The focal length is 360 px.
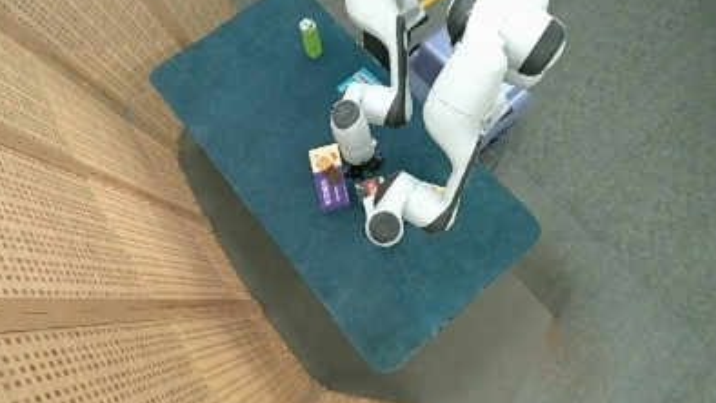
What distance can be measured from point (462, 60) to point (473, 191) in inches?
26.68

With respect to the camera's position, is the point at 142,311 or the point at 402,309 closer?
the point at 142,311

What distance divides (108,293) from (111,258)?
0.434 feet

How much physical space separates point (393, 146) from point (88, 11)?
4.118ft

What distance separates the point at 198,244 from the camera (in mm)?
1632

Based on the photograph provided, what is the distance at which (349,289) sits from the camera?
1145 mm

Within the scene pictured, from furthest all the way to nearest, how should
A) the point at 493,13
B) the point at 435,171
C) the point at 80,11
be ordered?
the point at 80,11 > the point at 435,171 > the point at 493,13

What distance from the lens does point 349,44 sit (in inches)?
54.21

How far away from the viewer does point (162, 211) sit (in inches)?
58.72

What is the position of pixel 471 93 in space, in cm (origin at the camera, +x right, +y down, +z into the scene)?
(20.0, -18.8, 60.4)

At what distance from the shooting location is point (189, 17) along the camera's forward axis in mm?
1881

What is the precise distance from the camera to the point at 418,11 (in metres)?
1.366

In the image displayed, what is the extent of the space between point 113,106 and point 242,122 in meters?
0.703

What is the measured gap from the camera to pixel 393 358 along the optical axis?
1.086 m

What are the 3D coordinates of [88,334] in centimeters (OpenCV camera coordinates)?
(-53.5, 26.5, 74.2)

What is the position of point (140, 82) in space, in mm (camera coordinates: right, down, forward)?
(-1004, -564, 1696)

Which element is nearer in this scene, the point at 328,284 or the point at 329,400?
the point at 328,284

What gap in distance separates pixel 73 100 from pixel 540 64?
1.494 metres

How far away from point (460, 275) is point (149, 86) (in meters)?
1.670

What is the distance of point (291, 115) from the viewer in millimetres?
1313

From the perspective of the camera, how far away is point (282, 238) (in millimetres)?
1199

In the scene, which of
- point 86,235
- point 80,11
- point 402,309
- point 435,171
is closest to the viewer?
point 86,235
